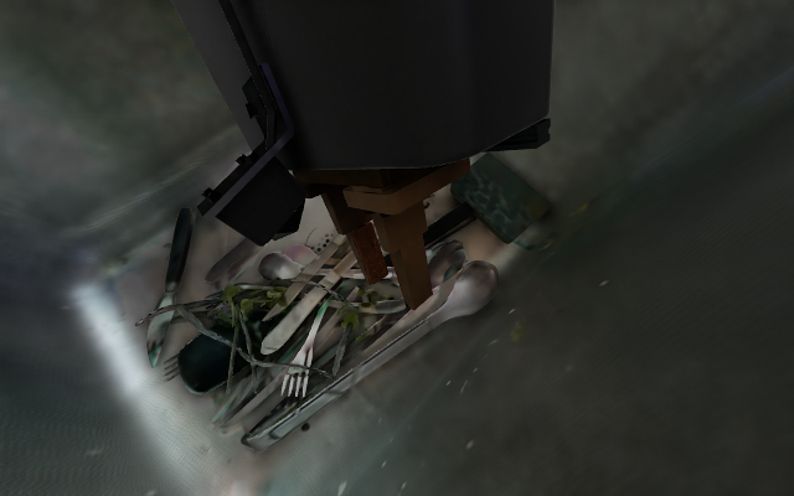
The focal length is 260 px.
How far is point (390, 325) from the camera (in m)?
0.277
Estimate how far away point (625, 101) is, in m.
0.211
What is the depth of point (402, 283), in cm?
11.7
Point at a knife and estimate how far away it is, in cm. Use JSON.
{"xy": [178, 268], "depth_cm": 29.5}
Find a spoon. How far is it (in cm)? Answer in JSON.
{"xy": [289, 269], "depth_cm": 29.5}
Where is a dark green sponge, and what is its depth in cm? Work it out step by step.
Location: (485, 192)
Edges: (478, 219), (519, 176)
Span in pixels = √((519 − 478)² + (219 − 176)²) = 59 px
Physical span ≈ 7.1 cm
Depth = focal length × physical span / span in pixels = 260 × 7.1 / 59 = 31.3 cm
